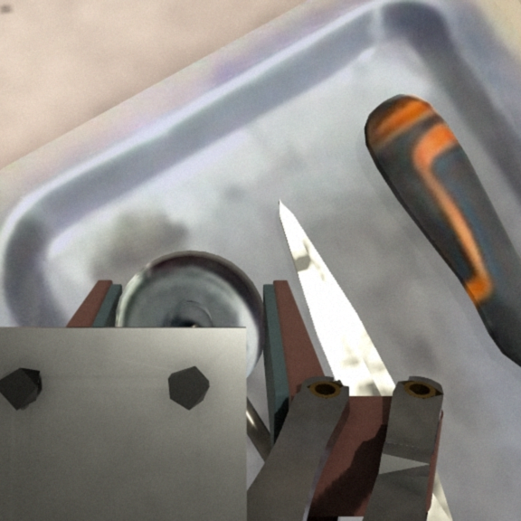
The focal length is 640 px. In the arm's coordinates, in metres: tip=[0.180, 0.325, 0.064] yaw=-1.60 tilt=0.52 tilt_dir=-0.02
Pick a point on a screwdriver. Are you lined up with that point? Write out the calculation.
Screwdriver: at (515, 298)
Where the gripper would land: (200, 320)
Gap right in the picture ≈ 0.104 m
Gap up in the picture ≈ 0.006 m
Picture right, in the arm's axes = (cos(yaw), sin(yaw)) = (cos(-1.60), sin(-1.60)) = (-0.029, -1.000)
Picture up, in the arm's axes = (-sin(yaw), cos(yaw)) = (1.000, -0.029)
Move = gap right × picture right + gap up × picture up = 0.104 × (-0.029, -1.000) + 0.006 × (1.000, -0.029) = (0.003, -0.104) m
New position = tip + move = (0.180, 0.325) + (0.003, -0.104) = (0.183, 0.221) m
Length of the move = √(0.003² + (-0.104)²) = 0.104 m
Lined up (within 0.02 m)? 0.104 ≥ 0.02, so no
